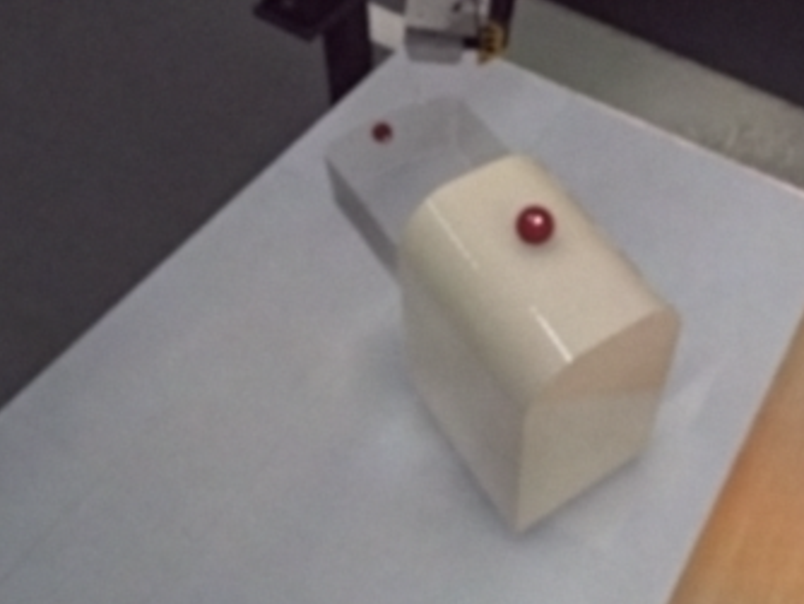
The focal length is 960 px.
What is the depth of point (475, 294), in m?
0.590
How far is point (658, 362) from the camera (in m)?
0.632
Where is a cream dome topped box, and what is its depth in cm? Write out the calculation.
Location: (432, 186)
Opposite edges: (387, 111), (622, 464)
Size in the image = √((622 - 387)² + (464 - 111)²) = 424 px
Physical size ≈ 32.1 cm
Depth = focal length × physical size / size in the image = 960 × 32.1 / 424 = 72.7 cm
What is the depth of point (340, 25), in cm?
113.1
